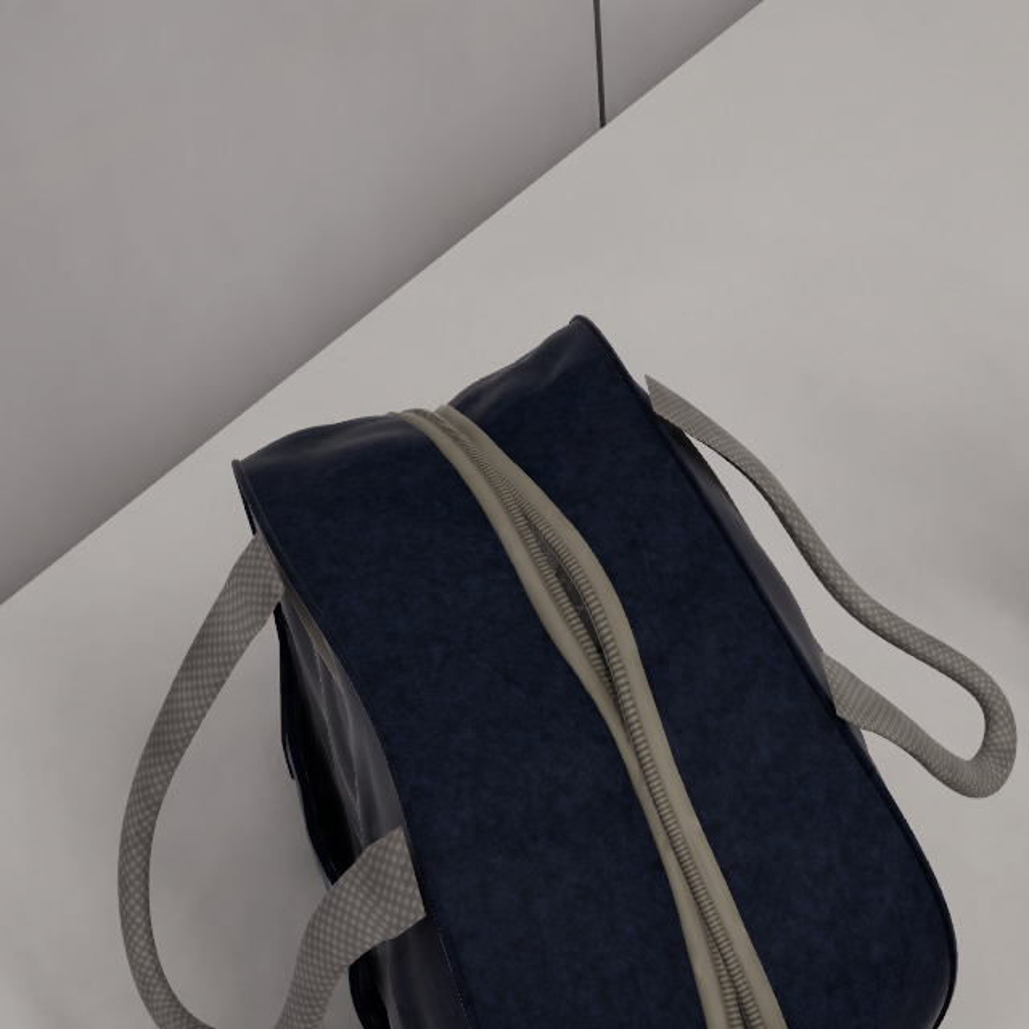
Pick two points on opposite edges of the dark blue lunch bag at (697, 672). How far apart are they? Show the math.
Real size ≈ 20.8 cm
Opposite edges: (176, 672), (986, 672)
Size in pixels = 986 − 176 = 810 px
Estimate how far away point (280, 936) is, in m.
0.58
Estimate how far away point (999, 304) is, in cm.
75.1
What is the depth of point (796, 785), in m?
0.38
